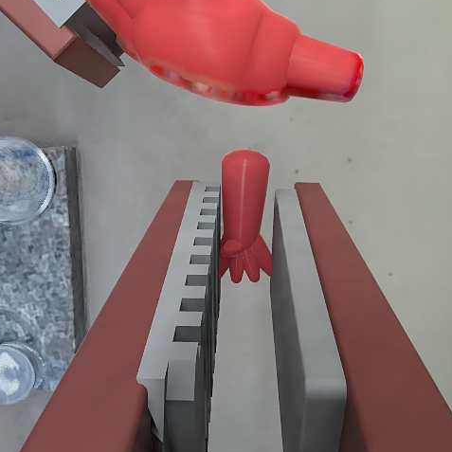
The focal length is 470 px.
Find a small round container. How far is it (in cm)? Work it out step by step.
Location: (6, 385)
Edge pixels: (6, 344), (6, 404)
Span in pixels = 404 − 344 = 60 px
Real span ≈ 2.8 cm
Distance = focal length × real span / span in pixels = 470 × 2.8 / 60 = 21.9 cm
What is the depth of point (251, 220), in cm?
7.0
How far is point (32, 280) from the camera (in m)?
0.21
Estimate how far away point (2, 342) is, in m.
0.22
